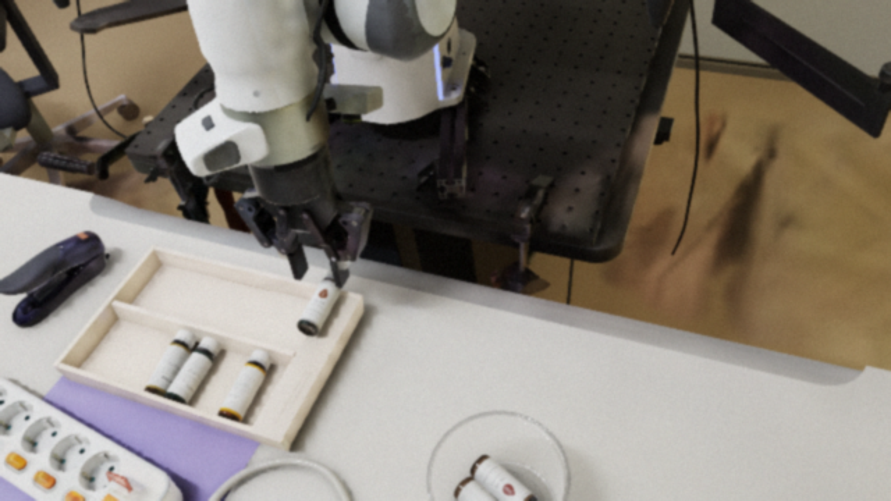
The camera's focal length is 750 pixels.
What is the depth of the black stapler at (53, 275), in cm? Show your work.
Physical size ≈ 6.3 cm
Endpoints: (38, 253), (69, 297)
Size in the image = √((69 - 38)² + (297 - 253)²) = 54 px
Distance = focal length · physical size / size in the image = 750 · 6.3 / 54 = 87.5 cm
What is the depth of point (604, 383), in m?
0.737
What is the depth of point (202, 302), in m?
0.867
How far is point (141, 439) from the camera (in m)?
0.757
